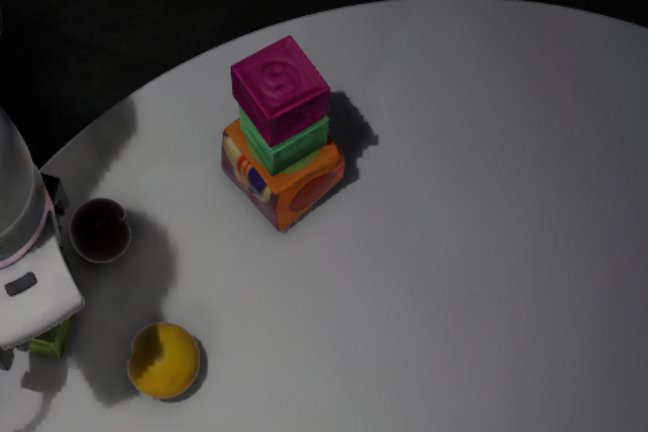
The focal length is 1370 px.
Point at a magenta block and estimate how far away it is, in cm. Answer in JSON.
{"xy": [286, 98], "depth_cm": 104.4}
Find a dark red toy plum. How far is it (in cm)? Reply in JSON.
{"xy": [98, 220], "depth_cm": 114.1}
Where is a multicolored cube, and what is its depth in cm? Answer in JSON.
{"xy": [306, 173], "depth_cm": 113.0}
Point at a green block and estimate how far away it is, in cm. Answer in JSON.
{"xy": [305, 146], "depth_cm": 112.4}
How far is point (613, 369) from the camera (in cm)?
114.9
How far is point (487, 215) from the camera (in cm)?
120.1
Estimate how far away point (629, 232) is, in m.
1.20
